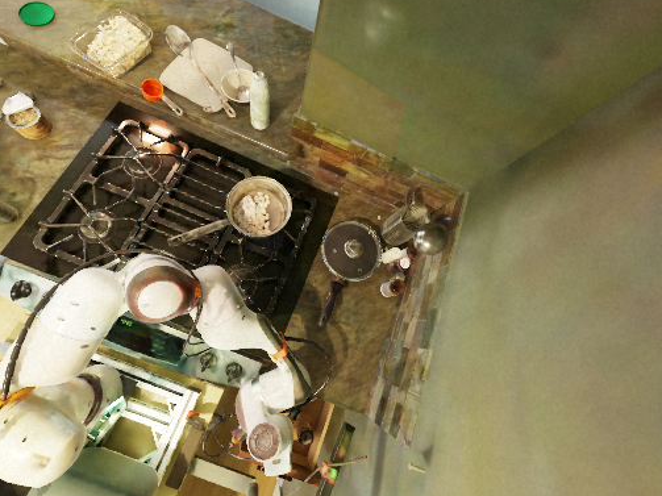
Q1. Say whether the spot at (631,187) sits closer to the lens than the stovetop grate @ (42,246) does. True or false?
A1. True.

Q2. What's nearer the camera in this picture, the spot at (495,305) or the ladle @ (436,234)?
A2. The spot at (495,305), it seems.

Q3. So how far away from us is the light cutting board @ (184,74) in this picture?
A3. Close to 92.9 centimeters.

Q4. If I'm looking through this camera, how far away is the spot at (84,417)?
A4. Looks like 80.5 centimeters.

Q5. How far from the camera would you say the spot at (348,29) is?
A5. The depth is 56.5 centimeters.

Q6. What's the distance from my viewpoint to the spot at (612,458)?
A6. The camera is 36.3 centimeters from the spot at (612,458).

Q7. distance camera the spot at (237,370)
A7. Somewhere near 98.4 centimeters.

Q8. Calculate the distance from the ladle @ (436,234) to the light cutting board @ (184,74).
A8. ~84.9 centimeters

